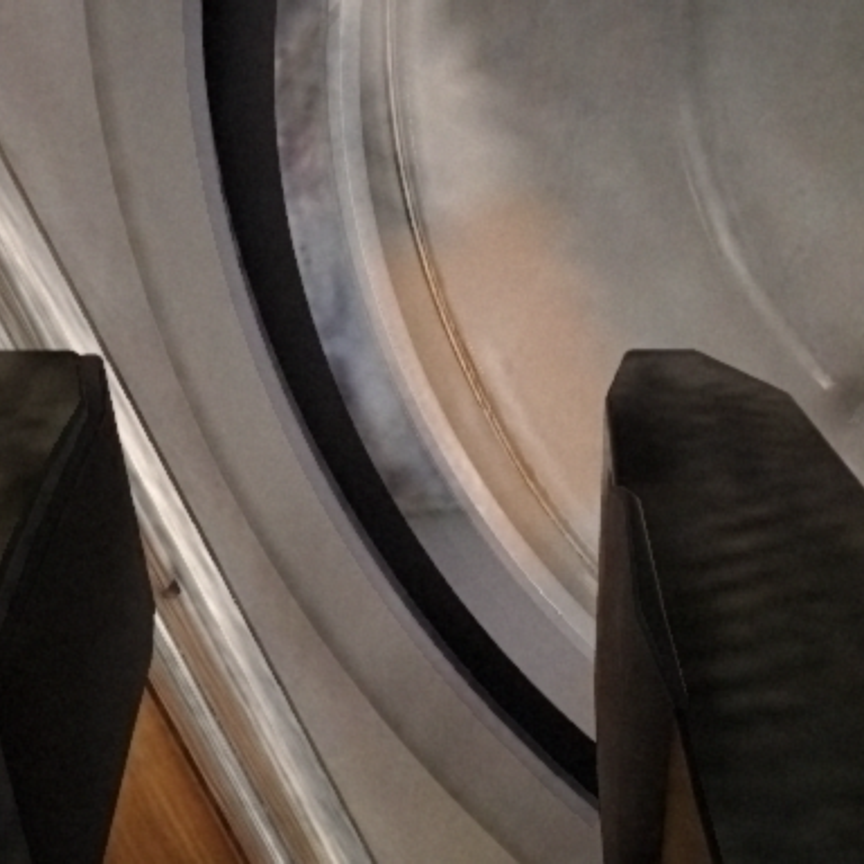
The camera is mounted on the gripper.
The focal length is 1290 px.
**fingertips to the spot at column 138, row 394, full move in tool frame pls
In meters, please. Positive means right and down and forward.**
-0.070, 0.075, 0.161

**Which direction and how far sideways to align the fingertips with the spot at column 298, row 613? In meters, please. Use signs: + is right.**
-0.037

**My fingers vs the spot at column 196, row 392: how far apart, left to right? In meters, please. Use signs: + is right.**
-0.042

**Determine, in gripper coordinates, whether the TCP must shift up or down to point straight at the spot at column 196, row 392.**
down

